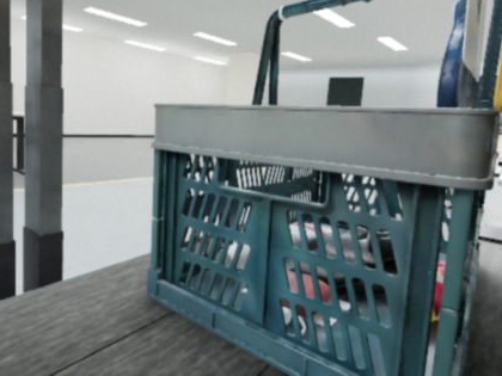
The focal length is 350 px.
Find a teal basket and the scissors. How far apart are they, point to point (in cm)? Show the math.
Teal basket: at (385, 149), depth ≈ 15.7 cm
Scissors: at (471, 4), depth ≈ 17.3 cm
Gap across the image ≈ 8.7 cm
Depth gap = 17.3 - 15.7 = 1.6 cm
Straight-line distance = sqrt(gap across the image^2 + depth gap^2) = sqrt(8.7^2 + 1.6^2) = 8.8 cm
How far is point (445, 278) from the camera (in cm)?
14.8
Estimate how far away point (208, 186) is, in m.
0.231
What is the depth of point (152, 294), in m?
0.263
